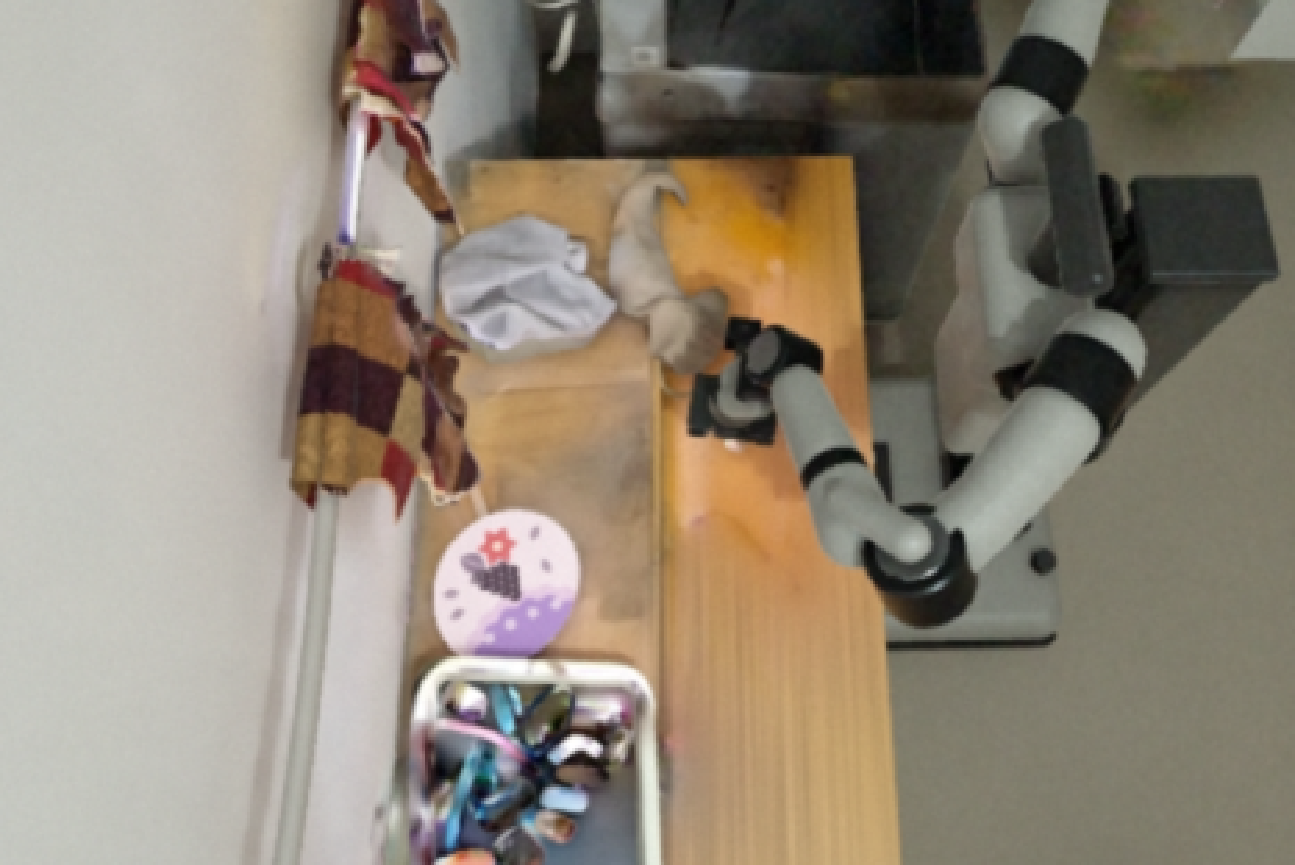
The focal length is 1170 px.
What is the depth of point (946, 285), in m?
2.453
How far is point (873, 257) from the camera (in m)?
2.113
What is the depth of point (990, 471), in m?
1.000
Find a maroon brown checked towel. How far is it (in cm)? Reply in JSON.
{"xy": [370, 385], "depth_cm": 91.7}
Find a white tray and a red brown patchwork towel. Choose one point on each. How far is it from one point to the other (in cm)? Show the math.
White tray: pixel (621, 858), depth ≈ 124.7 cm
Red brown patchwork towel: pixel (404, 62), depth ≈ 105.2 cm
Offset in the image plane ≈ 82.3 cm
Depth offset = 124.7 - 105.2 = 19.5 cm
Total distance = √(offset in the image plane² + depth offset²) = √(82.3² + 19.5²) = 84.6 cm
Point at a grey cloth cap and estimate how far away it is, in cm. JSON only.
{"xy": [493, 285], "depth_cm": 144.2}
